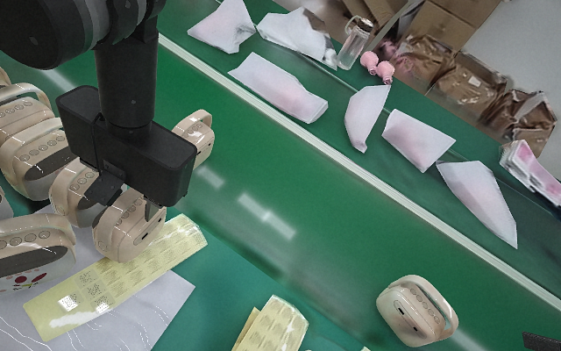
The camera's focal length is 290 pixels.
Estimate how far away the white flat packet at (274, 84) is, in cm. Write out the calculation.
Physical size ≈ 30.2 cm
Edge pixels: (241, 62), (320, 115)
Size in the image = √((320 − 241)² + (115 − 62)²) = 95 px
Distance = focal length × physical size / size in the image = 290 × 30.2 / 95 = 92.2 cm
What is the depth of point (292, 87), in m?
0.89
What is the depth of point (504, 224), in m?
0.88
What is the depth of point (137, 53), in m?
0.23
